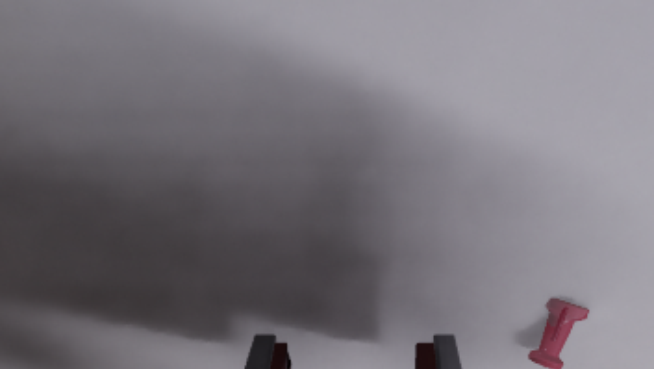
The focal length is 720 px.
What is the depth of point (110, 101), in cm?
11.2
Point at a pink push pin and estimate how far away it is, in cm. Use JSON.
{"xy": [560, 332], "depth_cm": 14.1}
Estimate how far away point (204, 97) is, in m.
0.11
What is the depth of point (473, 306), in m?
0.14
